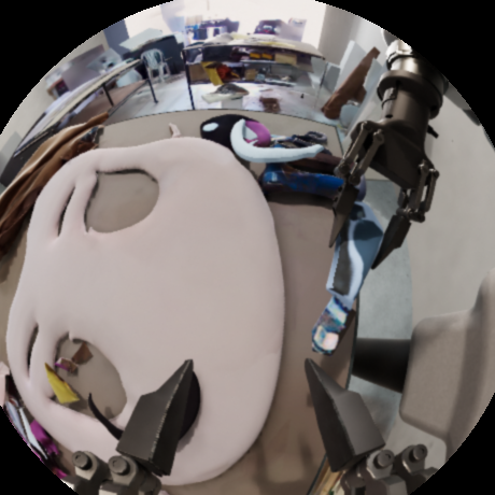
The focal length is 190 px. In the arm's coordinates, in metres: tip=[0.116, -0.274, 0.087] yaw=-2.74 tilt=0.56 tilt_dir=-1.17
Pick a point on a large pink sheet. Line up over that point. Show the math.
Large pink sheet: at (216, 238)
Where the gripper would land: (246, 338)
Offset right in the image ≈ -0.044 m
Offset up in the image ≈ 0.146 m
Image right, in the arm's axes = (cos(yaw), sin(yaw)) = (cos(-2.74), sin(-2.74)) = (-0.920, -0.391)
Image up, in the arm's axes = (-sin(yaw), cos(yaw)) = (0.391, -0.920)
Move = offset right × image right + offset up × image up = -0.044 × (-0.920, -0.391) + 0.146 × (0.391, -0.920) = (0.098, -0.117) m
Target = tip + move = (0.116, -0.274) + (0.098, -0.117) = (0.214, -0.391) m
Distance to move = √(0.098² + (-0.117)²) = 0.153 m
Lined up before moving (within 0.02 m)? 0.153 ≥ 0.02, so no
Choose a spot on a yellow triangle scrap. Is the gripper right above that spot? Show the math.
Yellow triangle scrap: at (59, 382)
Where the gripper would land: (246, 338)
Offset right in the image ≈ -0.361 m
Offset up in the image ≈ -0.134 m
Image right, in the arm's axes = (cos(yaw), sin(yaw)) = (cos(-2.74), sin(-2.74)) = (-0.920, -0.391)
Image up, in the arm's axes = (-sin(yaw), cos(yaw)) = (0.391, -0.920)
Move = offset right × image right + offset up × image up = -0.361 × (-0.920, -0.391) + (-0.134) × (0.391, -0.920) = (0.280, 0.264) m
Target = tip + move = (0.116, -0.274) + (0.280, 0.264) = (0.396, -0.010) m
Distance to move = √(0.280² + 0.264²) = 0.385 m
Lined up (within 0.02 m)? 0.385 ≥ 0.02, so no
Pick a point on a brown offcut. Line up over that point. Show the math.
Brown offcut: at (76, 358)
Where the gripper would land: (246, 338)
Offset right in the image ≈ -0.331 m
Offset up in the image ≈ -0.079 m
Image right, in the arm's axes = (cos(yaw), sin(yaw)) = (cos(-2.74), sin(-2.74)) = (-0.920, -0.391)
Image up, in the arm's axes = (-sin(yaw), cos(yaw)) = (0.391, -0.920)
Move = offset right × image right + offset up × image up = -0.331 × (-0.920, -0.391) + (-0.079) × (0.391, -0.920) = (0.274, 0.202) m
Target = tip + move = (0.116, -0.274) + (0.274, 0.202) = (0.390, -0.072) m
Distance to move = √(0.274² + 0.202²) = 0.340 m
Lined up before moving (within 0.02 m)? 0.340 ≥ 0.02, so no
